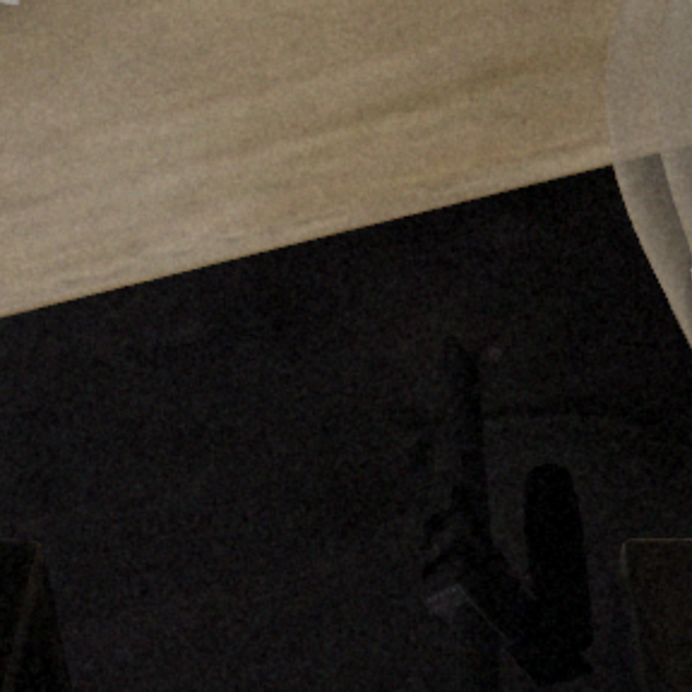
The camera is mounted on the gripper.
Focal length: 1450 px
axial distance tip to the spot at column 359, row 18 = 21.0 centimeters
